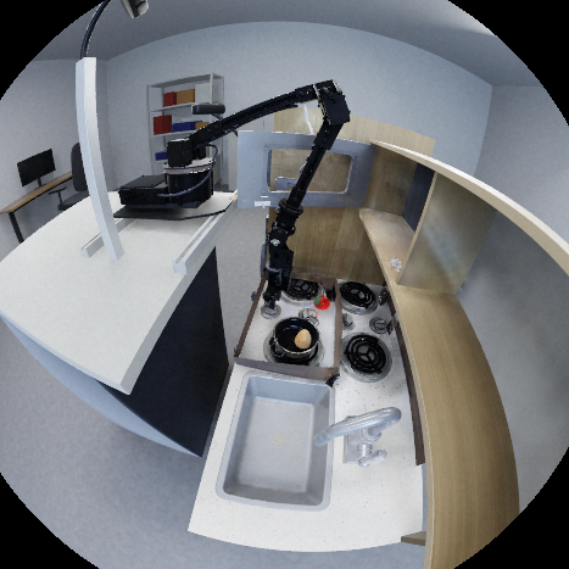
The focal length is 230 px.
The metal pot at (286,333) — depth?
50.1 cm
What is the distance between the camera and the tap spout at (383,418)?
21.0 cm
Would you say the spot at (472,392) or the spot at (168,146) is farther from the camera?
the spot at (168,146)
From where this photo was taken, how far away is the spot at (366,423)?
21.1 cm
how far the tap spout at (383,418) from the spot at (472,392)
11.0 cm
